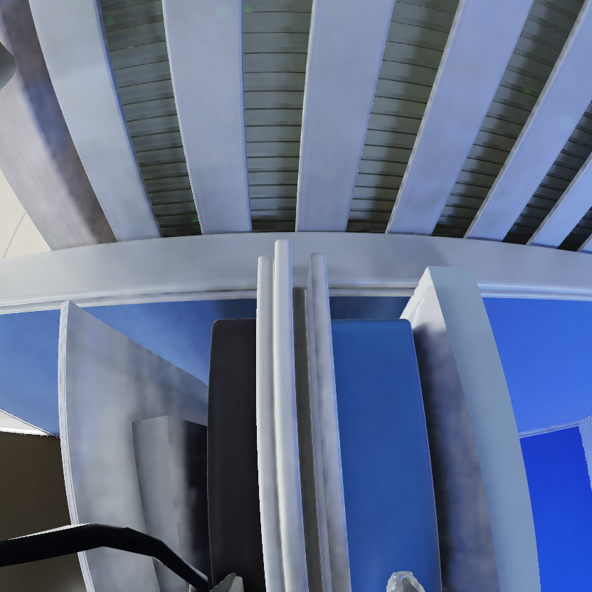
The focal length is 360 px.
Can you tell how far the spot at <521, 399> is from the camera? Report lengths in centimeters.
39.8 cm
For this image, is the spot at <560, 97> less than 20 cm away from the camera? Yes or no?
Yes
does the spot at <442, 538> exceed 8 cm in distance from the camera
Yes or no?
Yes
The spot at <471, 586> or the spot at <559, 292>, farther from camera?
The spot at <559, 292>
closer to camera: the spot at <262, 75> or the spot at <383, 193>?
The spot at <262, 75>
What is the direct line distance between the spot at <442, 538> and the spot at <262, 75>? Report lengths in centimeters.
19.2 cm
